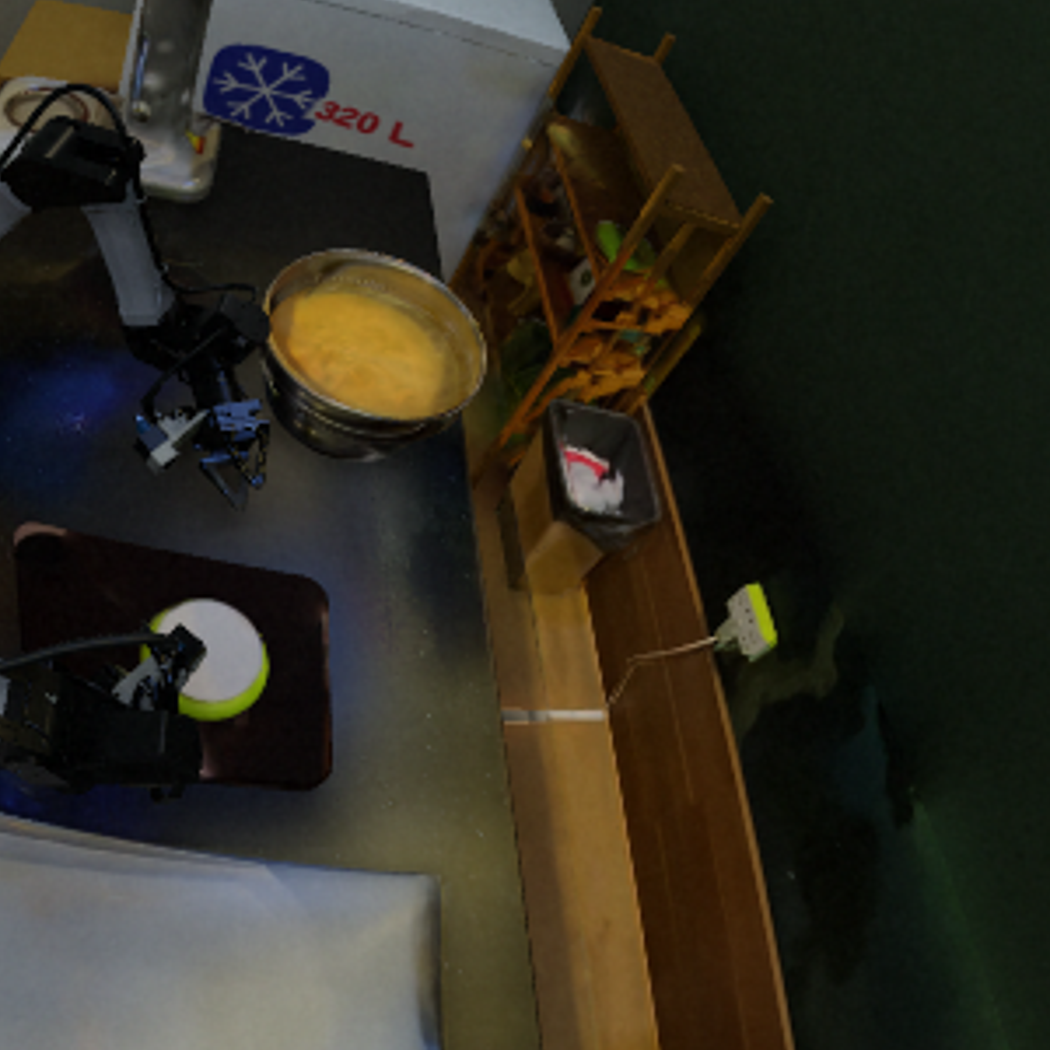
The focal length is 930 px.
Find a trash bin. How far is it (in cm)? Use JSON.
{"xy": [558, 530], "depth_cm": 210.1}
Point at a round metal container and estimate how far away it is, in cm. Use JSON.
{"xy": [337, 393], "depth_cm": 119.8}
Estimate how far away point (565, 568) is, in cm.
225.4
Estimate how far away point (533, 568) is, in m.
2.25
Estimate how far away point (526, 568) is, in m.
2.25
